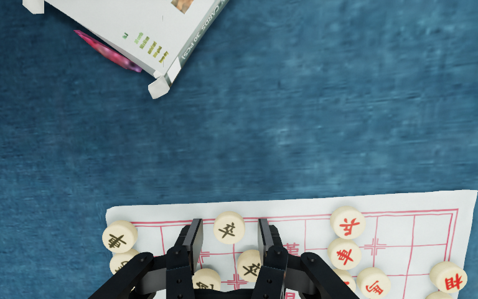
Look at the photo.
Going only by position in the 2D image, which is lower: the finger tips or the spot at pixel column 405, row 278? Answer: In the 2D image, the spot at pixel column 405, row 278 appears lower than the finger tips.
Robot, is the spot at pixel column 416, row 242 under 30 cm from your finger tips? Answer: Yes
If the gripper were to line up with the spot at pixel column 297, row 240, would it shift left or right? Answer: The spot at pixel column 297, row 240? right.
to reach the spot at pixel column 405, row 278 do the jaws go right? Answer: Yes
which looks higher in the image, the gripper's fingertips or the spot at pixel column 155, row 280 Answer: In the image, the gripper's fingertips appear higher than the spot at pixel column 155, row 280.
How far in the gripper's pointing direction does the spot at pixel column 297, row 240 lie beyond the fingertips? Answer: Around 1.1 cm to go.
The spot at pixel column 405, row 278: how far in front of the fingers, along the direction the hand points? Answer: Still 1.1 cm.
